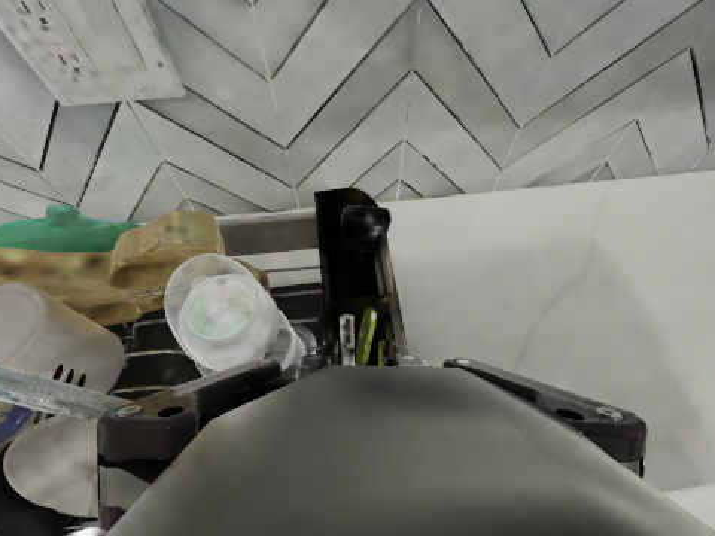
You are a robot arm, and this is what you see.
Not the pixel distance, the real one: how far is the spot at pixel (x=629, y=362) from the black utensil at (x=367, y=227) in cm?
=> about 33.5 cm
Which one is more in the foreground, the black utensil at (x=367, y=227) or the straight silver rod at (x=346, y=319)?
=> the straight silver rod
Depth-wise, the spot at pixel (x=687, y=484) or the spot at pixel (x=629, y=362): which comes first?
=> the spot at pixel (x=687, y=484)
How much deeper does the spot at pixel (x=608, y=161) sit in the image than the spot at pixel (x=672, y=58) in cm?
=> about 11.9 cm
